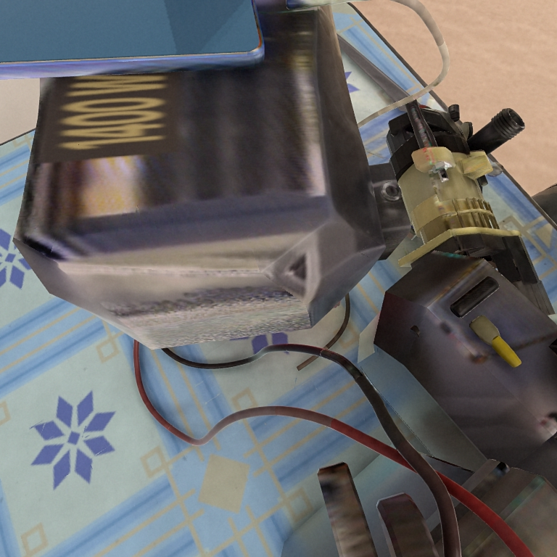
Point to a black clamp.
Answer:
(334, 489)

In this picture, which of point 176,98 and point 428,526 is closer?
point 428,526

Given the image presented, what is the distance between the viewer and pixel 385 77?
44.6 cm

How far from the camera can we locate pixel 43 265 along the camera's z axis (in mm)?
147

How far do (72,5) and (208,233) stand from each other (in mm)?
142

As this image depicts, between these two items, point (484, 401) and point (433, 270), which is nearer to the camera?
point (484, 401)

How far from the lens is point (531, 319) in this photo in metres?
0.18

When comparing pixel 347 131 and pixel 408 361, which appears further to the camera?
pixel 408 361

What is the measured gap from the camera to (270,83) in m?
0.16

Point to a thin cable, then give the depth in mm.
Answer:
[423, 14], 193 mm

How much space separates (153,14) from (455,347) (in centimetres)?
22.4

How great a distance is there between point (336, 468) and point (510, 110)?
331 millimetres

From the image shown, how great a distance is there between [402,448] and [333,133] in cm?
13.6

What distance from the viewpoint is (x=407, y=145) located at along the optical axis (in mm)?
305

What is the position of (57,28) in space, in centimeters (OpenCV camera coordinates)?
(-10.6, -12.0, 16.6)

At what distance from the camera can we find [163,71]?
0.17 meters

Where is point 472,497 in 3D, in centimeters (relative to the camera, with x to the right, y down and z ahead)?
(6.7, 7.6, 12.0)

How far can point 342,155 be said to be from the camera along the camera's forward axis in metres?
0.16

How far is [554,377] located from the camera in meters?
0.17
